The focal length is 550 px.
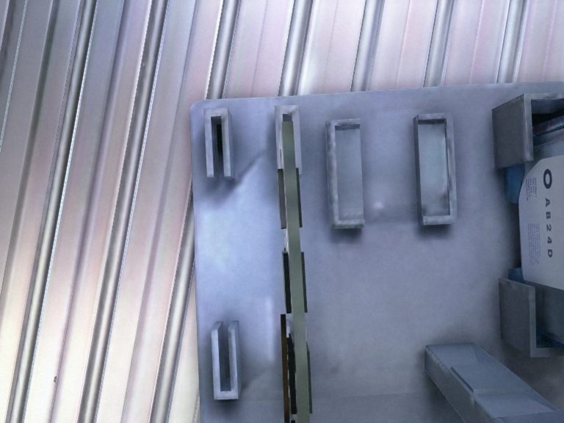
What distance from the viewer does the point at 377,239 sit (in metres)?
0.30

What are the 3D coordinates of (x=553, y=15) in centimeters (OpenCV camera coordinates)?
(15.2, -11.0, 30.5)

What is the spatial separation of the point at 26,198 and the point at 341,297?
184mm

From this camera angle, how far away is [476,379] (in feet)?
0.75

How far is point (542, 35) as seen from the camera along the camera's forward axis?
0.30 metres

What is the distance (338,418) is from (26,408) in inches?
6.82

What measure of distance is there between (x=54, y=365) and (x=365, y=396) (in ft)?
0.57

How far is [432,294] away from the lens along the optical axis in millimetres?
297

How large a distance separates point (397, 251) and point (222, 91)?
134mm

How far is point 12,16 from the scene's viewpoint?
1.030ft

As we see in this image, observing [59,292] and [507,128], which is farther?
[59,292]

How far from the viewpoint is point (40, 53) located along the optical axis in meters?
0.31

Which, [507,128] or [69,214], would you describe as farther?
[69,214]

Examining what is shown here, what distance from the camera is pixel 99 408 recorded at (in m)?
0.30

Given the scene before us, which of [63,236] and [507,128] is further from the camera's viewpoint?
[63,236]

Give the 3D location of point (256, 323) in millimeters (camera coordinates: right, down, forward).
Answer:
(-14, 61, 298)

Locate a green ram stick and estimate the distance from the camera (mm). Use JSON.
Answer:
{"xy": [288, 221], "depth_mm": 71}

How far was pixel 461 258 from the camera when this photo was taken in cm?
29.8
